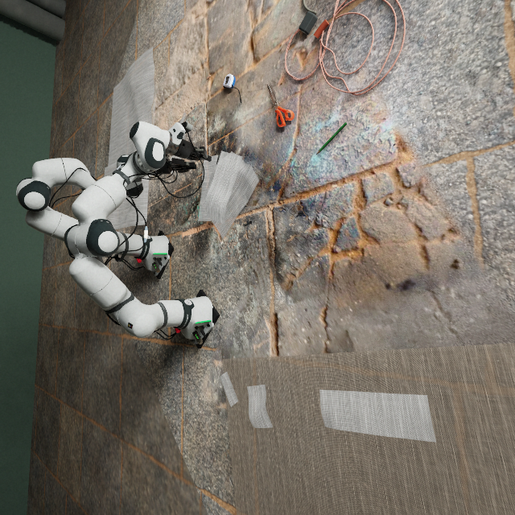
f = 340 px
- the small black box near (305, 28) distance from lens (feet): 4.0
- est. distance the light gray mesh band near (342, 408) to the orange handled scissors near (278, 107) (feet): 3.5
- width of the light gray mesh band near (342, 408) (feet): 0.4
